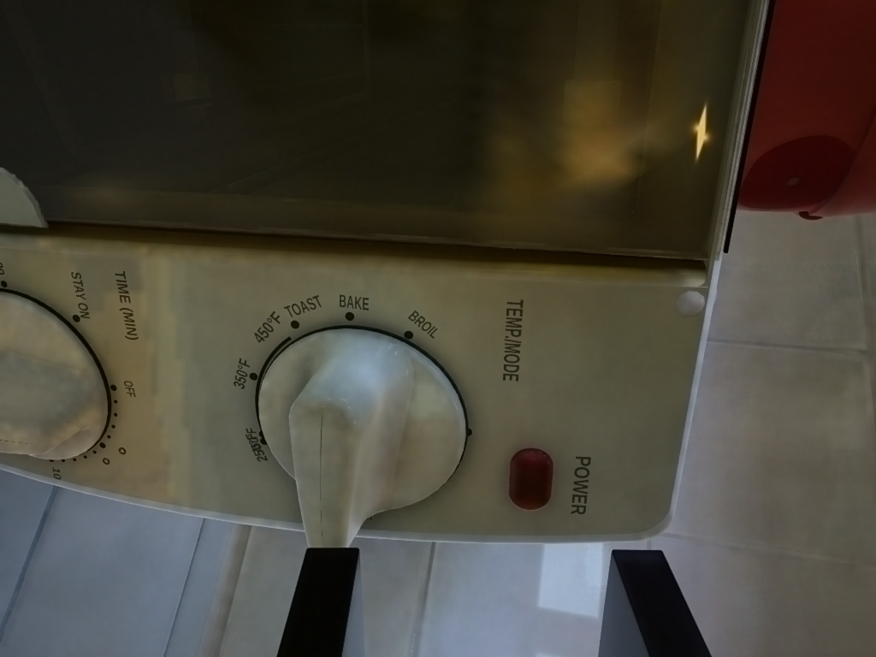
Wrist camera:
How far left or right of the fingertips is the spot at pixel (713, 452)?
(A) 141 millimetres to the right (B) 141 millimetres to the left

A

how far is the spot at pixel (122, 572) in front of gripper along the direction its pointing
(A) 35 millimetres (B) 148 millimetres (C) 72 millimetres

B

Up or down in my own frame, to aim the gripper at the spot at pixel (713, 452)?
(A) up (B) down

B

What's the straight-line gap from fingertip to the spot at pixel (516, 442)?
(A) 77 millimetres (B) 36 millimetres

B

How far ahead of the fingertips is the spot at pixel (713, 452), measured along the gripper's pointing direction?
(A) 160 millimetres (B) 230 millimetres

B

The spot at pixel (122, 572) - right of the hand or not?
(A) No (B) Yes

A

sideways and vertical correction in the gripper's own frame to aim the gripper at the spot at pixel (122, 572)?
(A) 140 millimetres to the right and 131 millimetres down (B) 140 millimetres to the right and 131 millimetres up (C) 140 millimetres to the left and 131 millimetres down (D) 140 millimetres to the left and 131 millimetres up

C

